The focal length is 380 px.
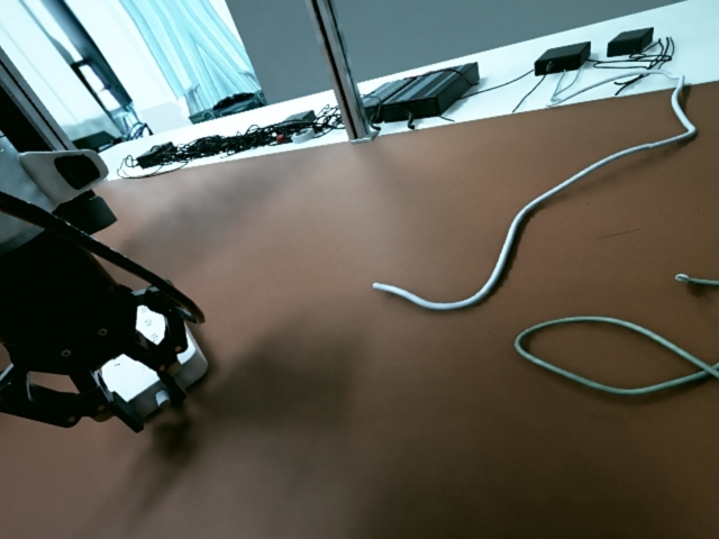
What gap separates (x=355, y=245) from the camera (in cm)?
48.9

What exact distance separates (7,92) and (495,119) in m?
1.492

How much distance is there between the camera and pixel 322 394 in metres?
0.312

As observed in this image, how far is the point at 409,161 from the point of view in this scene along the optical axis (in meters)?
0.665

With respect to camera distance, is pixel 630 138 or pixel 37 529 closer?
pixel 37 529

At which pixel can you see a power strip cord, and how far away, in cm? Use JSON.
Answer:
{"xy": [601, 163], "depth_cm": 43.1}

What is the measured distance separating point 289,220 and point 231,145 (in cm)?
67.9

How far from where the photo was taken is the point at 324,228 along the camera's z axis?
1.819 ft

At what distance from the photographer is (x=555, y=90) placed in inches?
28.34

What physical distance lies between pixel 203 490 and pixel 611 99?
0.766m

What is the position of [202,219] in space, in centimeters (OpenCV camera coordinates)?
(-31.0, -9.9, 74.5)

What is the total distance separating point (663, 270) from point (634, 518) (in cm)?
20.5

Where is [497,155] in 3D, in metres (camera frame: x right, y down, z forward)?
(0.211, -0.175, 0.576)

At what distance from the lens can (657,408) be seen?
0.228m

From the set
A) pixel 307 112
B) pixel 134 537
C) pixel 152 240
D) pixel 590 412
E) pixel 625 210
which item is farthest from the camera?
pixel 307 112

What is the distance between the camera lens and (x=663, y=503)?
0.629 ft

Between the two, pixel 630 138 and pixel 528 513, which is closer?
pixel 528 513

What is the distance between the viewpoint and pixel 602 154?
1.591 feet
